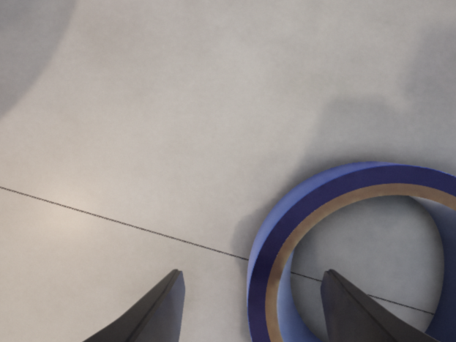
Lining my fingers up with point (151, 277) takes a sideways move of 40 millimeters to the left.
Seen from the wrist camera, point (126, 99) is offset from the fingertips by 50 millimeters to the left.
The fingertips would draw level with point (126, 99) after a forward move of 65 millimeters.
